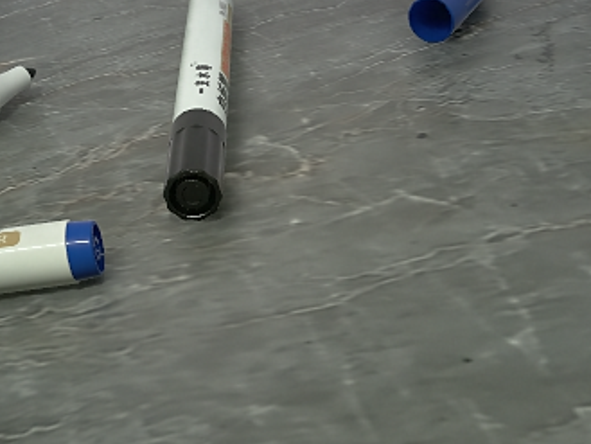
How far from the camera would you say the black pen cap near (200, 169) is?
Close to 11.3 inches.
Which has the larger depth value, the white pen near (207, 69) or the spot at (313, 308)?
The white pen near (207, 69), it's more distant.
Camera distance of the spot at (324, 419)?
8.8 inches.
The spot at (352, 168) closer than the spot at (257, 13)?
Yes.
